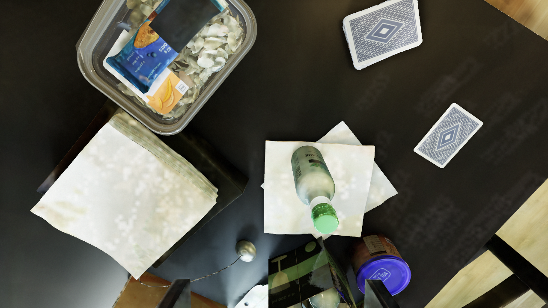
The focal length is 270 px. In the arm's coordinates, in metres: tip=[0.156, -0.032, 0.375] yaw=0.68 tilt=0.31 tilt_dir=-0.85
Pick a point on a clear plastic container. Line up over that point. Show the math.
Clear plastic container: at (99, 12)
Going straight down, the gripper lands at: (273, 128)
Gap right in the image ≈ -0.185 m
Gap up in the image ≈ 0.150 m
Image right, in the arm's axes = (cos(yaw), sin(yaw)) = (cos(0.68), sin(0.68)) = (0.778, 0.629)
Image up, in the arm's axes = (-sin(yaw), cos(yaw)) = (-0.629, 0.778)
Move = gap right · image right + gap up · image up = -0.185 · (0.778, 0.629) + 0.150 · (-0.629, 0.778) = (-0.238, 0.000) m
Goal = tip + move = (0.156, -0.032) + (-0.238, 0.000) = (-0.082, -0.032) m
Length of the move = √((-0.238)² + 0.000²) = 0.238 m
Lined up before the move (within 0.02 m)? 0.238 ≥ 0.02, so no
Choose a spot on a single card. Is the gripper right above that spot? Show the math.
Single card: at (466, 124)
Going straight down, the gripper lands at: (273, 128)
Gap right in the image ≈ 0.291 m
Gap up in the image ≈ 0.008 m
Image right, in the arm's axes = (cos(yaw), sin(yaw)) = (cos(0.68), sin(0.68)) = (0.778, 0.629)
Image up, in the arm's axes = (-sin(yaw), cos(yaw)) = (-0.629, 0.778)
Move = gap right · image right + gap up · image up = 0.291 · (0.778, 0.629) + 0.008 · (-0.629, 0.778) = (0.221, 0.189) m
Goal = tip + move = (0.156, -0.032) + (0.221, 0.189) = (0.377, 0.157) m
Length of the move = √(0.221² + 0.189²) = 0.291 m
Lined up (within 0.02 m)? 0.291 ≥ 0.02, so no
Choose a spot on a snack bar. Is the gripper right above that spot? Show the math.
Snack bar: at (147, 39)
Going straight down, the gripper lands at: (273, 128)
Gap right in the image ≈ -0.133 m
Gap up in the image ≈ 0.123 m
Image right, in the arm's axes = (cos(yaw), sin(yaw)) = (cos(0.68), sin(0.68)) = (0.778, 0.629)
Image up, in the arm's axes = (-sin(yaw), cos(yaw)) = (-0.629, 0.778)
Move = gap right · image right + gap up · image up = -0.133 · (0.778, 0.629) + 0.123 · (-0.629, 0.778) = (-0.181, 0.012) m
Goal = tip + move = (0.156, -0.032) + (-0.181, 0.012) = (-0.025, -0.020) m
Length of the move = √((-0.181)² + 0.012²) = 0.181 m
Lined up (within 0.02 m)? 0.181 ≥ 0.02, so no
